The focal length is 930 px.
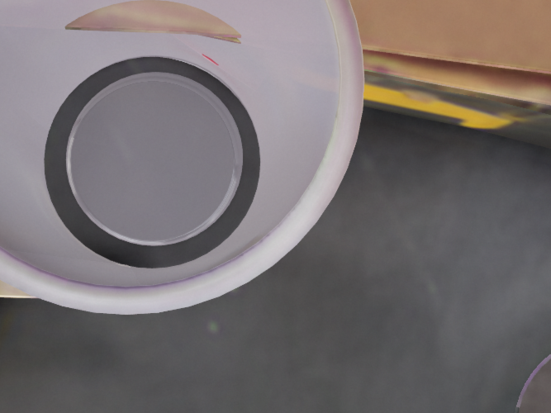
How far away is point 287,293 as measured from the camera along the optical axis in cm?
23.2

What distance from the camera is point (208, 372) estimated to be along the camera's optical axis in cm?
22.8

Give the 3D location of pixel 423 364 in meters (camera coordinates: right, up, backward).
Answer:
(0.037, -0.040, -0.234)

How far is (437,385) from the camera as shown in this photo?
0.766 ft

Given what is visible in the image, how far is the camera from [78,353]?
22.6 centimetres

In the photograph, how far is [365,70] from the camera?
0.653 feet

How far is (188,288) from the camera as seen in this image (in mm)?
130

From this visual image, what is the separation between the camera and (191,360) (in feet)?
0.75

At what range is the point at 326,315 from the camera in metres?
0.23

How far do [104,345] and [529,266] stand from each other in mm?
110

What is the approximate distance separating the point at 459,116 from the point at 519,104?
0.070 ft

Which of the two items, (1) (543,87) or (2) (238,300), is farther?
(2) (238,300)

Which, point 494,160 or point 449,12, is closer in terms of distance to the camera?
point 449,12

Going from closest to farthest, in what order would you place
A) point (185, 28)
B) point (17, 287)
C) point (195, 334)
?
point (17, 287) → point (185, 28) → point (195, 334)

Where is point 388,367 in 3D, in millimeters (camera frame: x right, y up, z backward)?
(28, -41, -233)

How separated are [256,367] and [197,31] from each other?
0.281ft

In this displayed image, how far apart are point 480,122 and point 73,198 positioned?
0.10 m
